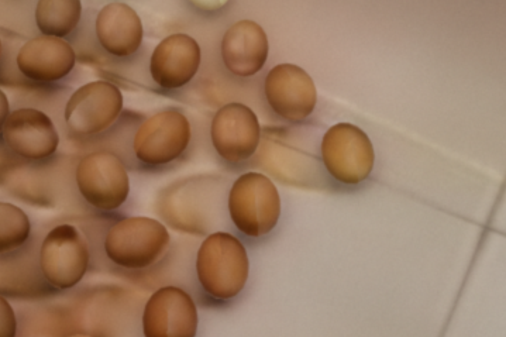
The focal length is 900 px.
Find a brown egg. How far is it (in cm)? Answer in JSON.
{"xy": [179, 323], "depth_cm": 67.5}
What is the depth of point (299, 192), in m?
0.754
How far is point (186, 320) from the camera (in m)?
0.678
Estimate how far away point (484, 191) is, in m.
0.736
